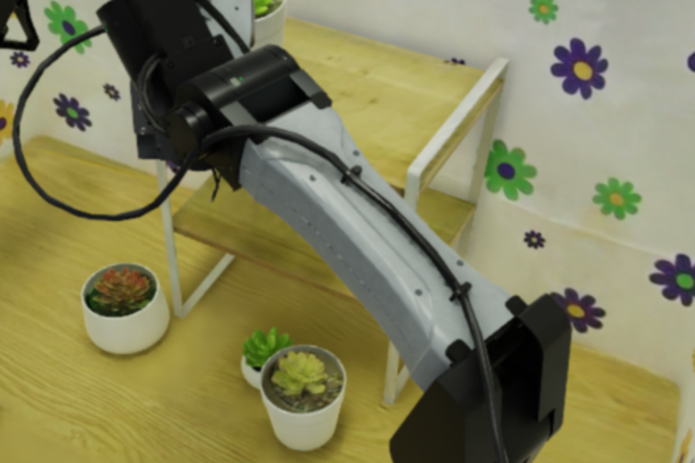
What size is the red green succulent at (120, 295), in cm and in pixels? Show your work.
Physical span ≈ 11.2 cm
Edges: (113, 264), (135, 352)
Apparent span = sqrt((135 - 113)^2 + (352 - 264)^2) = 91 px
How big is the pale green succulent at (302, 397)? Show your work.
Physical span ≈ 11.6 cm
Edges: (302, 344), (302, 450)
Apparent span = 450 - 344 = 106 px
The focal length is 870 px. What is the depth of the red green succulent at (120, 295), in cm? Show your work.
Distance = focal length * physical span / apparent span = 870 * 11.2 / 91 = 107.1 cm
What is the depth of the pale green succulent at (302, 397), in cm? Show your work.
Distance = focal length * physical span / apparent span = 870 * 11.6 / 106 = 95.2 cm
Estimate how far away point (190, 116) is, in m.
0.52
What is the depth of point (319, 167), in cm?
50.2
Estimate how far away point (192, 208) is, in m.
0.99
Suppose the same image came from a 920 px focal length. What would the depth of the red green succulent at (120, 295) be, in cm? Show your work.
Distance = focal length * physical span / apparent span = 920 * 11.2 / 91 = 113.2 cm
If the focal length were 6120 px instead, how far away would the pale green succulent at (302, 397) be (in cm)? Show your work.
Distance = focal length * physical span / apparent span = 6120 * 11.6 / 106 = 669.7 cm
